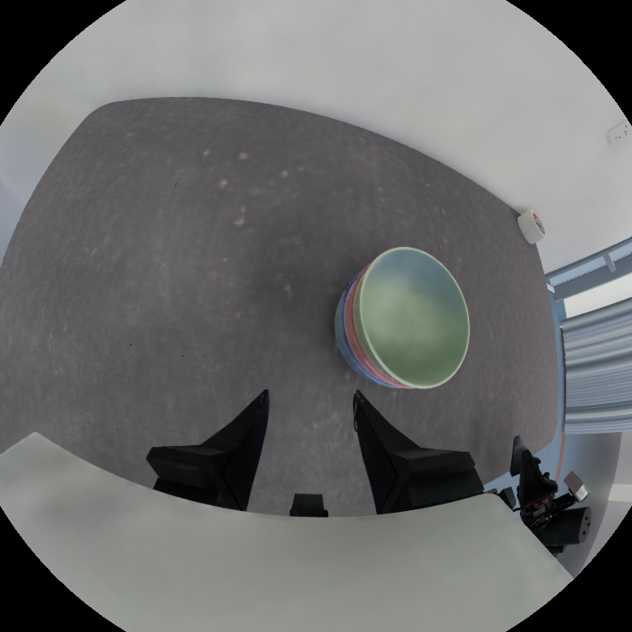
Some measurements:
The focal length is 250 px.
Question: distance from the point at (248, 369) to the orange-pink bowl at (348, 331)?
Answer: 128 mm

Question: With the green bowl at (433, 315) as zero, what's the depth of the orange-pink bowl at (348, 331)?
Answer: -56 mm

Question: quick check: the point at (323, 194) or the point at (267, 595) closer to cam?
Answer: the point at (267, 595)

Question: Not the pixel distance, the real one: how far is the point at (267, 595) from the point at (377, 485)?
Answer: 117 mm

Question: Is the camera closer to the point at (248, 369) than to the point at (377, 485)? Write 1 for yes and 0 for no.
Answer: 0

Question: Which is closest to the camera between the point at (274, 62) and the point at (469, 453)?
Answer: the point at (469, 453)

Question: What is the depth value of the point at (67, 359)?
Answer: 213 mm

